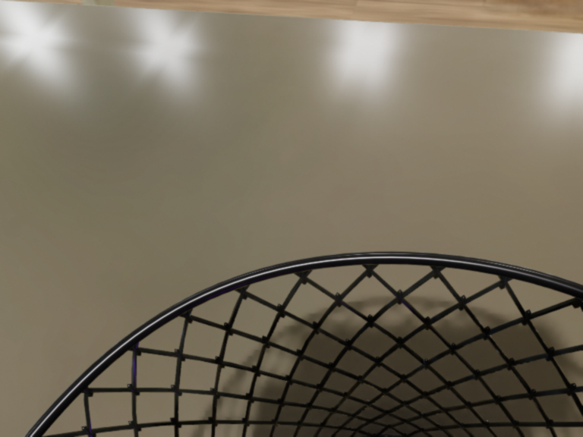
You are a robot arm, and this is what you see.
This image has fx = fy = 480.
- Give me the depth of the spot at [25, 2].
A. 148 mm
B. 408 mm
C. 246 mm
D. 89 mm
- B
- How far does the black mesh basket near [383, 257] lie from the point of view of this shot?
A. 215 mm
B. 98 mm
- B
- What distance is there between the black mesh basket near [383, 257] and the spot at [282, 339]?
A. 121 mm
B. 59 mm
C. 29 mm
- A
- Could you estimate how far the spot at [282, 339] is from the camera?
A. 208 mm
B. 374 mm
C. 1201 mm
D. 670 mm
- A
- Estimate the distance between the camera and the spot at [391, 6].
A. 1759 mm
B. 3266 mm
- A
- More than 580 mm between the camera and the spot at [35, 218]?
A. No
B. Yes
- A
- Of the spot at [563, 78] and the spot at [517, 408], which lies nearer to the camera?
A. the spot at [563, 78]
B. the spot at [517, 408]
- B
